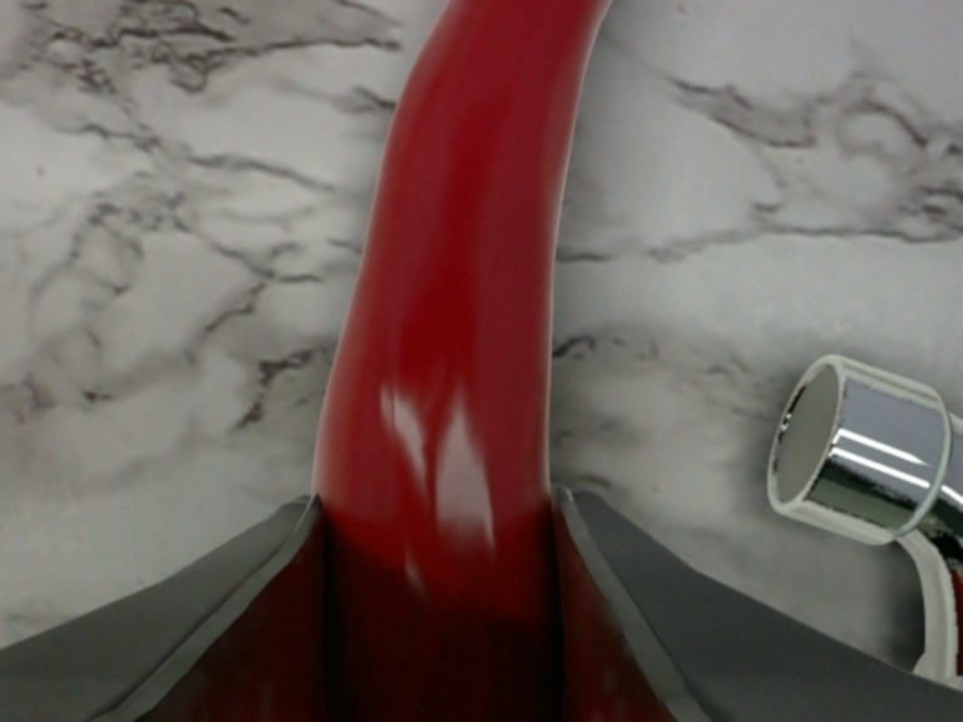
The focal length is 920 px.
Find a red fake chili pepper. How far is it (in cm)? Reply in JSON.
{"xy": [474, 483], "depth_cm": 9.7}
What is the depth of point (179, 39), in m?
0.132
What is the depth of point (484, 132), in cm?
10.3
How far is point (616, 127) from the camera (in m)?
0.132
